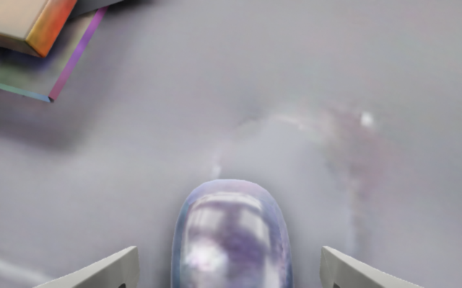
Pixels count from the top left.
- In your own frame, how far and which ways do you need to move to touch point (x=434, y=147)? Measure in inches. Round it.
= 4 to the right, 1 up, 2 forward
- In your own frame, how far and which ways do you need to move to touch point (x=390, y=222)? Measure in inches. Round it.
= 3 to the right, 0 up, 1 forward
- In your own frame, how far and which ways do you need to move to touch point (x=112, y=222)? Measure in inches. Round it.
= 2 to the left, 0 up, 1 forward
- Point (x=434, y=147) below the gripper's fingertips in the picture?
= no
